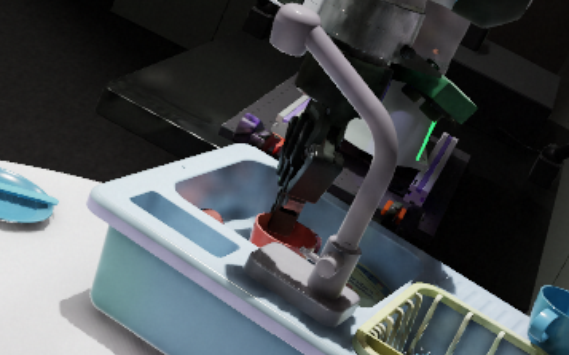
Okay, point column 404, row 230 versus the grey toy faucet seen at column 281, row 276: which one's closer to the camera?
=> the grey toy faucet seen at column 281, row 276
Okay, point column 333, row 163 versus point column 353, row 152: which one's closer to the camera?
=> point column 333, row 163
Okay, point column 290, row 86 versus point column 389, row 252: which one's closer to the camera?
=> point column 389, row 252
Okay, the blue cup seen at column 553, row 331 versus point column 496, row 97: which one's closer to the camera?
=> the blue cup seen at column 553, row 331
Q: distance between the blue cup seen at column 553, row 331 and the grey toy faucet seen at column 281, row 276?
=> Around 10.0 in.
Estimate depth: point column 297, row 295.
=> The depth is 36.9 in.
